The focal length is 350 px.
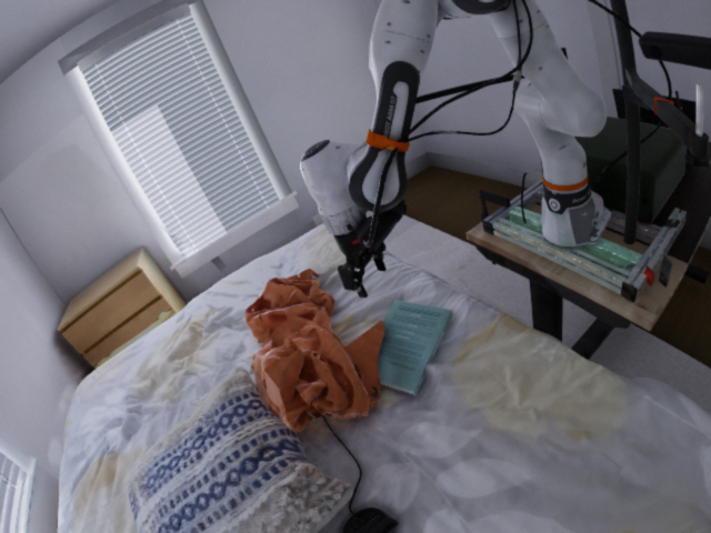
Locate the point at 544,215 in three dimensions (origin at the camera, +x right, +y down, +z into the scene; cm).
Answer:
(48.3, -12.9, 80.9)

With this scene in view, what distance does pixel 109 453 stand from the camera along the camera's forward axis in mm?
847

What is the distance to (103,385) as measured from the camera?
114.8 cm

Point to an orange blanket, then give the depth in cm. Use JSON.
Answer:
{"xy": [331, 380], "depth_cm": 67.5}

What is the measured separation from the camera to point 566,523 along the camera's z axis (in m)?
0.392

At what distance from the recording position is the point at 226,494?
0.541 meters

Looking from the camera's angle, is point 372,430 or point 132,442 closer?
point 372,430

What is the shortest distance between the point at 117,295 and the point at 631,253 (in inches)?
101.75

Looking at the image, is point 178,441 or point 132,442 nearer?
point 178,441

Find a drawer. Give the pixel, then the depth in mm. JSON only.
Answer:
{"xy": [129, 304], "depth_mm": 2024}

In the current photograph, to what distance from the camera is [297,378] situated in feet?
2.307

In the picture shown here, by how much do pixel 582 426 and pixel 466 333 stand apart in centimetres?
35.8

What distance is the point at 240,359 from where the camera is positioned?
1.021 m

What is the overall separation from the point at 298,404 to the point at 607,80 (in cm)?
203.9

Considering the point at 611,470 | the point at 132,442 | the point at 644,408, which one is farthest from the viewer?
the point at 132,442

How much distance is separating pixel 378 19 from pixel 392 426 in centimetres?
77.6

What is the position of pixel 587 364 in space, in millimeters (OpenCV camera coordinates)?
(471, 200, 595)

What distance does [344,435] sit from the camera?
0.708m

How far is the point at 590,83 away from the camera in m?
1.483

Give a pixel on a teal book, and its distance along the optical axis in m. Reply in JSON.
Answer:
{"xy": [421, 322], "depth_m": 0.850}
